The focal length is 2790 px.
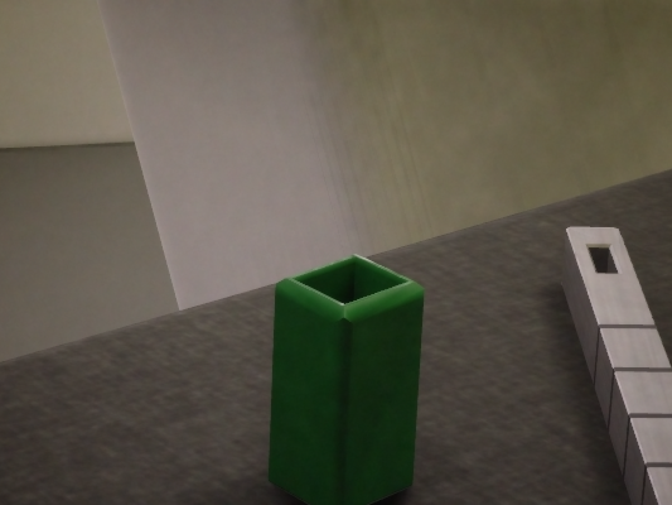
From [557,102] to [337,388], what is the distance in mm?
301

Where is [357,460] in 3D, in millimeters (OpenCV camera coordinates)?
(4, 39, 519)

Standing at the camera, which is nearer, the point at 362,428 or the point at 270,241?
the point at 362,428

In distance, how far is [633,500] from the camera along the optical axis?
0.532 meters

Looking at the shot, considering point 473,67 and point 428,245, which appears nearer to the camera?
point 428,245

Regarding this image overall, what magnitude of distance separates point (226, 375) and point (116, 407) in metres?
0.027

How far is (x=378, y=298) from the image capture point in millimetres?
511

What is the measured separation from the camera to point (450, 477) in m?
0.542

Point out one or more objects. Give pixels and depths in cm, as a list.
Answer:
- bar [619, 318]: 57.8 cm
- handle [348, 359]: 50.8 cm

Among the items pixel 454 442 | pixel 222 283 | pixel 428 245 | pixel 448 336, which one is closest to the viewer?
pixel 454 442

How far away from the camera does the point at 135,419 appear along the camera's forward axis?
0.558 meters

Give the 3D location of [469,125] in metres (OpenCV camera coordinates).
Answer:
(0.037, -0.035, 0.778)

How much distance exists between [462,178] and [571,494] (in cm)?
24.5

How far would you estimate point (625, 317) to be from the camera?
578mm

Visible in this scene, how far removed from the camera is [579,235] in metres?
0.617

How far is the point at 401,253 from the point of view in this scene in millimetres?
642

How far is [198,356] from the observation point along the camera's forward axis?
0.586m

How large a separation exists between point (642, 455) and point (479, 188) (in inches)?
10.24
